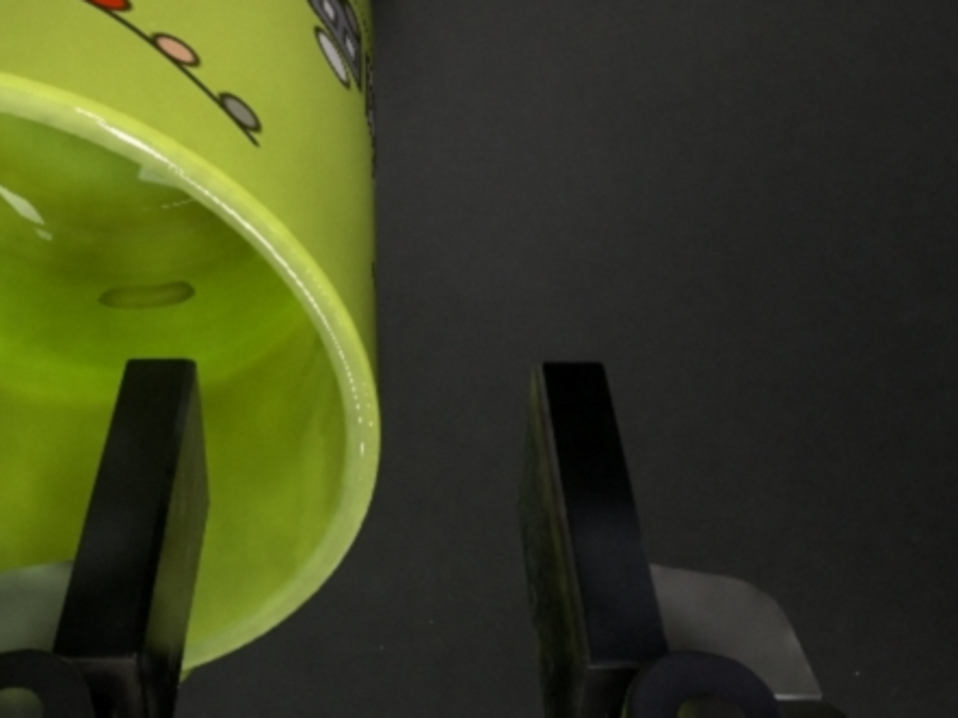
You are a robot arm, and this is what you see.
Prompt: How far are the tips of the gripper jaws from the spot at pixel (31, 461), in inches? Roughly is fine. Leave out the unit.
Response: 3

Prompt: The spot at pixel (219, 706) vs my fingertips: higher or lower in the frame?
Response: lower

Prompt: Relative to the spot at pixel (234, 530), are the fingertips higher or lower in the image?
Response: higher

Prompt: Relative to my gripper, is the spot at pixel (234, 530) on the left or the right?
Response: left

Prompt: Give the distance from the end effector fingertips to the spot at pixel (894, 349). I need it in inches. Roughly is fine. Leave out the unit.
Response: 6

